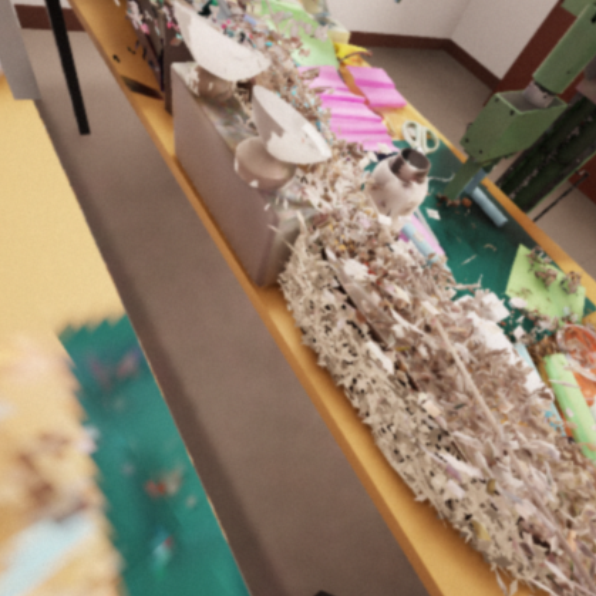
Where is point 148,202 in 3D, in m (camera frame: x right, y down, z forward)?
(-0.593, -0.378, 1.387)

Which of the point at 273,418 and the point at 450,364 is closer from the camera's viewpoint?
the point at 450,364

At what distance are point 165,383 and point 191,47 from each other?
0.908 m

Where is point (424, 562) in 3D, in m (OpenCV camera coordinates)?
(0.113, 0.236, 0.307)

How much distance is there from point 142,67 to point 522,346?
0.735m

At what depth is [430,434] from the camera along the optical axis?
275mm

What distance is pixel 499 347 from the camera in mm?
415

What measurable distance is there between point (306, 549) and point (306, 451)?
0.240 metres

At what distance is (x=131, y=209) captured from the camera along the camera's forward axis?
4.417ft

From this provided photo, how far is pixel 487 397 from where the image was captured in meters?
0.275

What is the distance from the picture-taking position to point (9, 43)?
1333 mm

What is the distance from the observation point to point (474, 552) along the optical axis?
322 mm

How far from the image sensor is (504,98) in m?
0.426

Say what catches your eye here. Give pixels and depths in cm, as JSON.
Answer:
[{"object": "pale green handled scissors", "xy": [421, 138], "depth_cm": 70.6}]

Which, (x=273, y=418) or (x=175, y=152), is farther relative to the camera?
(x=273, y=418)

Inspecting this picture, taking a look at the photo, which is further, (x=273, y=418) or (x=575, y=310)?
(x=273, y=418)

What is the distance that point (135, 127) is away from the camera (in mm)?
1600

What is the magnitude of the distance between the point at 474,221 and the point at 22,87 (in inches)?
72.65
